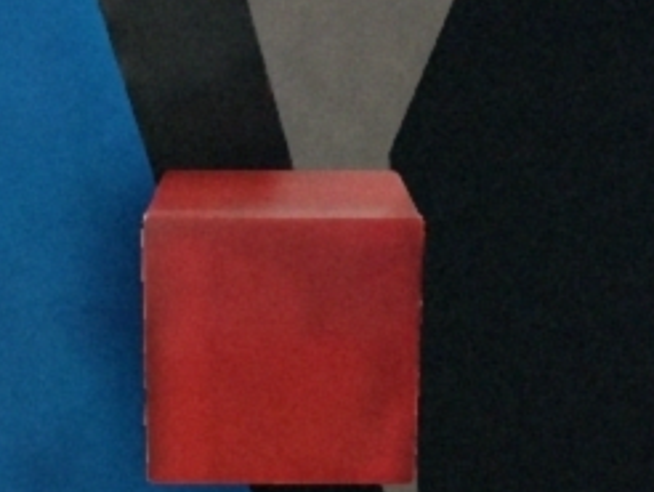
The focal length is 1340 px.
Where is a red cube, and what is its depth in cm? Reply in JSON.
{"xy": [325, 373], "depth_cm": 14.2}
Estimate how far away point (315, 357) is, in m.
0.14
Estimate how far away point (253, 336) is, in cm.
14.1
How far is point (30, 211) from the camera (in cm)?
16.8
